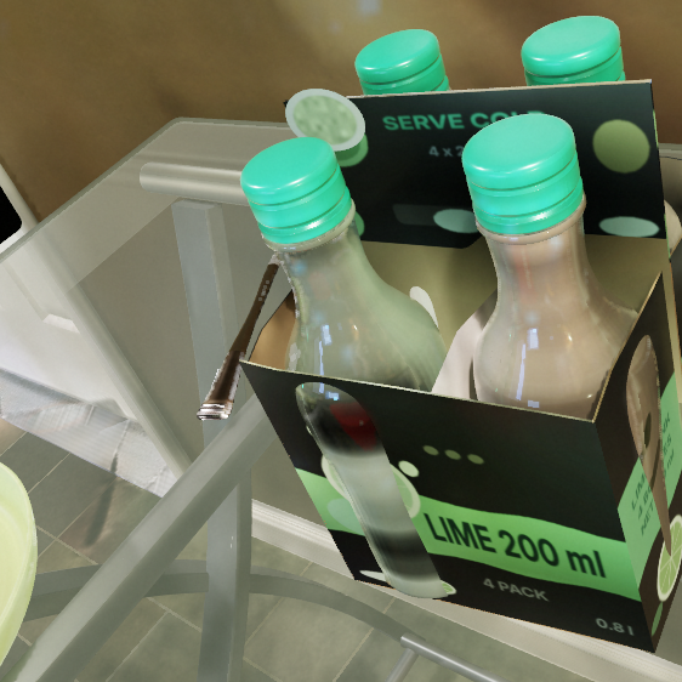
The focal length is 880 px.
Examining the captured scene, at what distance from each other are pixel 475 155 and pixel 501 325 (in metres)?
0.05

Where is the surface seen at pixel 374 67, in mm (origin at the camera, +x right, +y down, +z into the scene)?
(10, -78, 252)

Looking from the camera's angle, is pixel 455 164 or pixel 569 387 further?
pixel 455 164

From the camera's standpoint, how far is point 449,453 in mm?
240

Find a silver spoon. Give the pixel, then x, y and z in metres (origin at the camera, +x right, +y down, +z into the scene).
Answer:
[227, 387], at (-0.055, 0.023, 0.433)

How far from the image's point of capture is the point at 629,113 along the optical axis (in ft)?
0.67

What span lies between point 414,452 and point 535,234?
7.9 centimetres

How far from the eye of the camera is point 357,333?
9.50 inches

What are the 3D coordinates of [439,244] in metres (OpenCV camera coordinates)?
(0.030, -0.029, 0.267)

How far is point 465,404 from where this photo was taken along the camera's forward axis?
221mm

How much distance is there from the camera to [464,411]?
224 mm

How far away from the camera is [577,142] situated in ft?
0.71

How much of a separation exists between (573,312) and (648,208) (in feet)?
0.11

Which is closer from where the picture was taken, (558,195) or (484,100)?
(558,195)

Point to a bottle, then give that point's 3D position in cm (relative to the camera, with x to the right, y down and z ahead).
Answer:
(337, 307), at (-0.1, -0.9, 23.8)

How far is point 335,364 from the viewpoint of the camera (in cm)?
24.4

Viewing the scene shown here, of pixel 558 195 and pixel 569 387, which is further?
pixel 569 387

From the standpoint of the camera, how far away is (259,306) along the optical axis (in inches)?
18.43

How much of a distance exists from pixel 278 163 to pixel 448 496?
108 millimetres
